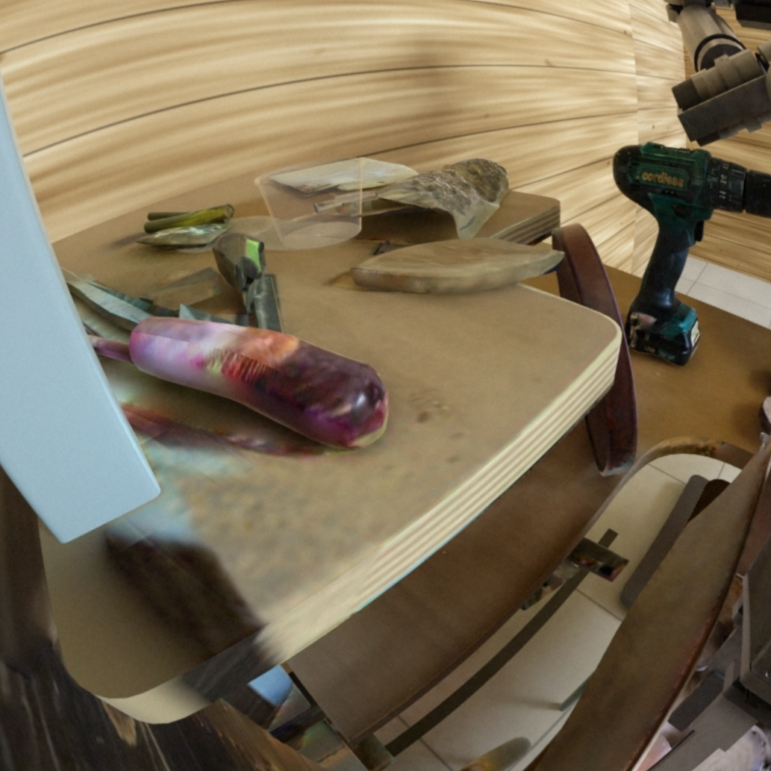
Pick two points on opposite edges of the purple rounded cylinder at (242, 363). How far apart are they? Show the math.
True size ≈ 2.4 cm
Opposite edges: (230, 399), (255, 327)
Size in the image = √((255 − 230)² + (399 − 327)²) = 76 px
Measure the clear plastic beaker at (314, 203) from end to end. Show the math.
True size ≈ 5.9 cm
Opposite edges: (269, 213), (361, 194)
Size in the image = √((361 − 269)² + (213 − 194)²) = 94 px
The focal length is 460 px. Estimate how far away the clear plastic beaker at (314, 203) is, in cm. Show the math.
Distance = focal length × true size ÷ size in the image = 460 × 5.9 ÷ 94 = 28.9 cm
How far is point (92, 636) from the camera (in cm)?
8.3
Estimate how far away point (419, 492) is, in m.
0.109
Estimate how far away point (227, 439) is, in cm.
14.1
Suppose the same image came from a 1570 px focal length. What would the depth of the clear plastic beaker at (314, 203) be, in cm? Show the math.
Distance = focal length × true size ÷ size in the image = 1570 × 5.9 ÷ 94 = 98.5 cm
